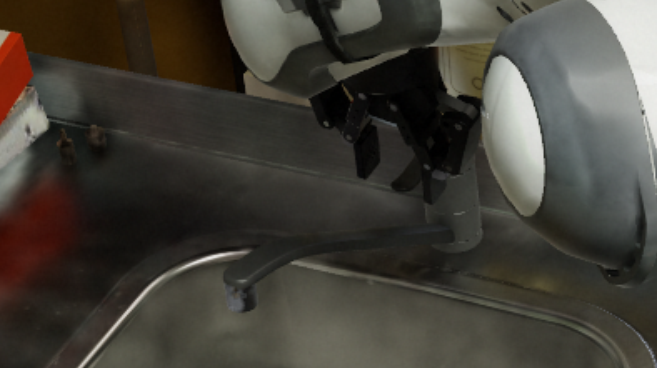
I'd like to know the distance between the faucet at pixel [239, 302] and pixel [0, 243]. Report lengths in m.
Approximately 0.36m.
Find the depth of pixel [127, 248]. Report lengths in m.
I'd estimate 1.70m.
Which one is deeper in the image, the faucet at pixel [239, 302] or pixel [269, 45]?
The faucet at pixel [239, 302] is further.
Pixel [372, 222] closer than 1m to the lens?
No
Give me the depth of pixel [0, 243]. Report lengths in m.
Depth: 1.73m.
